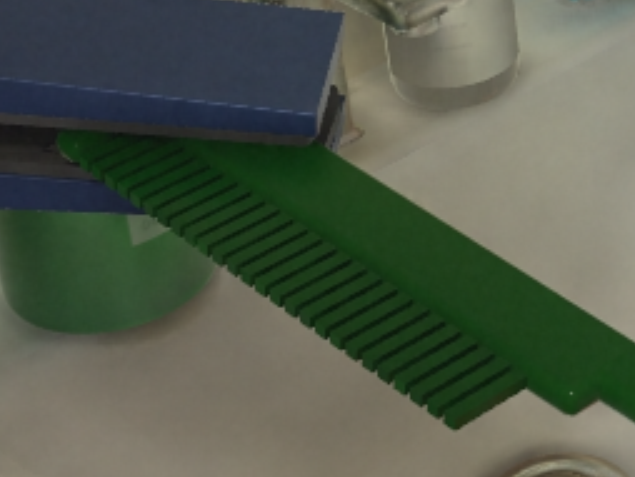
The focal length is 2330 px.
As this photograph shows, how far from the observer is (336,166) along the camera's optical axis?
11.97 inches

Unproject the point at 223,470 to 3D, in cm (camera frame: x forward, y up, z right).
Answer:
(106.9, -10.6, -4.3)

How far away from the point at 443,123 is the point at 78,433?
0.240 m

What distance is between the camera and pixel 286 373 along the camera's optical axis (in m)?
1.090

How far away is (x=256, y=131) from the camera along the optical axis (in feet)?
1.004

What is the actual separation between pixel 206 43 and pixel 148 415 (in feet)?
2.444

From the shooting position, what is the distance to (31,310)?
102.1cm

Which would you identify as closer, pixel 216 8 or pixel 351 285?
pixel 351 285

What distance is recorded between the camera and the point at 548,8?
1209 mm

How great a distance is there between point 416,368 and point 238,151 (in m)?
0.049

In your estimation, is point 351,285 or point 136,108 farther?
point 136,108

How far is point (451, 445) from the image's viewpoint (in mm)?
1120

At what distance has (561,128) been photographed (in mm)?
1160

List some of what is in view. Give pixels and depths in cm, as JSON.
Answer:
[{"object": "green comb", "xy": [396, 313], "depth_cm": 28.2}]

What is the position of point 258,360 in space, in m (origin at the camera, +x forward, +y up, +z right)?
(1.082, -0.057, -0.027)

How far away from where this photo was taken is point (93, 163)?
30.7 cm

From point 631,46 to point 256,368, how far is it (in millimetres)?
263
